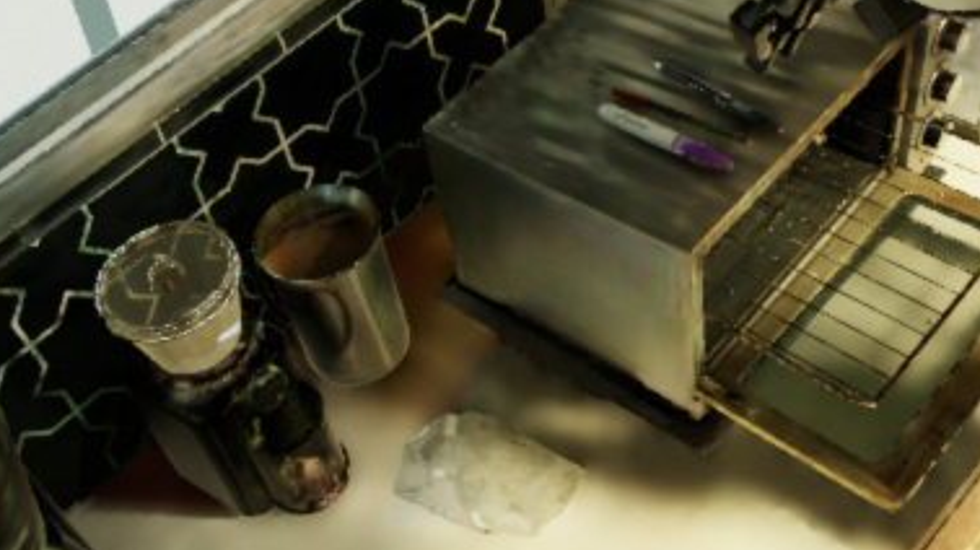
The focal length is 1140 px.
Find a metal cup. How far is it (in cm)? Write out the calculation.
Location: (366, 320)
Edge pixels: (300, 189), (349, 386)
Apparent size = √((349 − 300)² + (386 − 189)²) = 203 px
Actual size ≈ 21.4 cm
Distance from the camera = focal length × actual size ÷ apparent size = 1140 × 21.4 ÷ 203 = 120.2 cm
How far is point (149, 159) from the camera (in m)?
1.058
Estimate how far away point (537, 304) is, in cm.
114.6
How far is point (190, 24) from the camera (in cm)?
110.4
